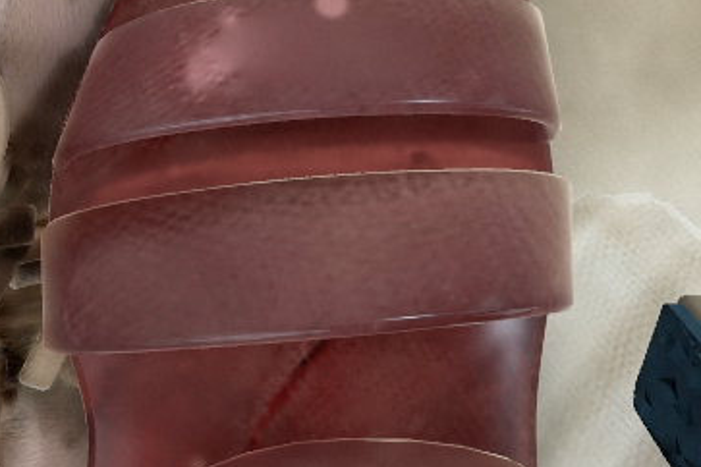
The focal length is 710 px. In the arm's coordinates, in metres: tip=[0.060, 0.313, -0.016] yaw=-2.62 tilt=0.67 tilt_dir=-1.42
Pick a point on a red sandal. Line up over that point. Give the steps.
Red sandal: at (352, 54)
Going straight down, the gripper lands at: (275, 350)
Gap right in the picture ≈ 0.004 m
Gap up in the picture ≈ 0.038 m
Picture right, in the arm's axes = (cos(yaw), sin(yaw)) = (cos(-2.62), sin(-2.62)) = (-0.867, -0.498)
Picture up, in the arm's axes = (-sin(yaw), cos(yaw)) = (0.498, -0.867)
Move = gap right * picture right + gap up * picture up = 0.004 * (-0.867, -0.498) + 0.038 * (0.498, -0.867) = (0.015, -0.035) m
New position = tip + move = (0.060, 0.313) + (0.015, -0.035) = (0.075, 0.278) m
Distance to move = sqrt(0.015^2 + (-0.035)^2) = 0.038 m
Lined up before the move (within 0.02 m)? 0.038 >= 0.02, so no
